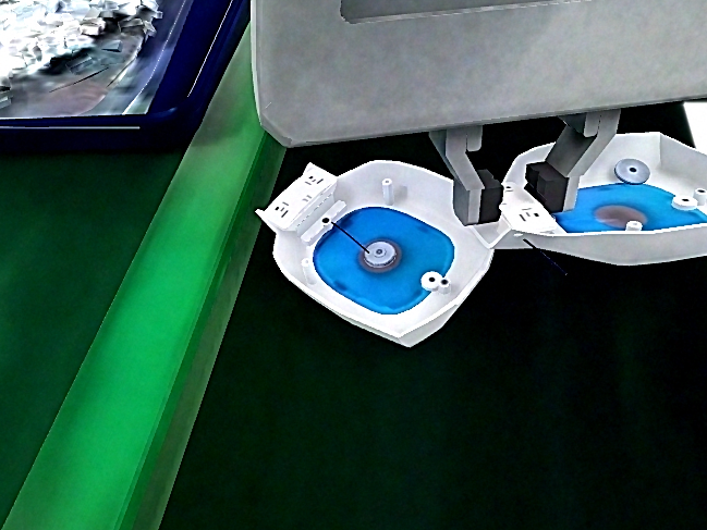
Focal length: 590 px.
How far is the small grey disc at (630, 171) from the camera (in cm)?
26.2
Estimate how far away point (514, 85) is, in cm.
20.0
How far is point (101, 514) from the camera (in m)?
0.225
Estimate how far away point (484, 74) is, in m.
0.197
